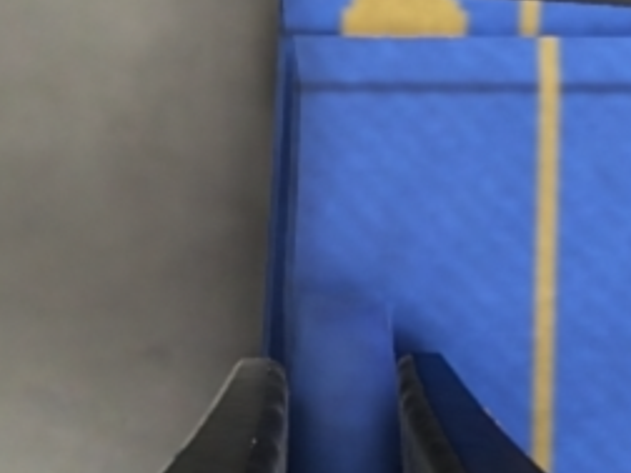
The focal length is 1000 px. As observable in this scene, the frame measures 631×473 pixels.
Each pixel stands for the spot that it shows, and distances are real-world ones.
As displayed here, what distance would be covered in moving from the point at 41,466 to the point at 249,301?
37mm

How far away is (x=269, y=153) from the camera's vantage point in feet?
0.44

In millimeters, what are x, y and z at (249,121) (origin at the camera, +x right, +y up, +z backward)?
(-9, 16, -133)

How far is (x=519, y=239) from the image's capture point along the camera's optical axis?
0.12m

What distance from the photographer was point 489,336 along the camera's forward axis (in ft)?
0.39

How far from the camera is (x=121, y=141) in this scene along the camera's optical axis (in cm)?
13.3

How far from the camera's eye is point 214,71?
131 mm

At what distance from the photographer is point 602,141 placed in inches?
4.57

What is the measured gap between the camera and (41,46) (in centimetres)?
13.0

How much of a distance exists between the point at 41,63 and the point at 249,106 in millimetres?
28

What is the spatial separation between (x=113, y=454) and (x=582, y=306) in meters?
0.07

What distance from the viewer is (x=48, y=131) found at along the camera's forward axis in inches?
5.23

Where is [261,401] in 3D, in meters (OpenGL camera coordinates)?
(-0.005, -0.016, -0.103)

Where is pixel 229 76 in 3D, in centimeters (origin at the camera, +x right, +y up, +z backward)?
(-1.2, 2.2, -13.2)

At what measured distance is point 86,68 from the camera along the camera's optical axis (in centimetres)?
13.1
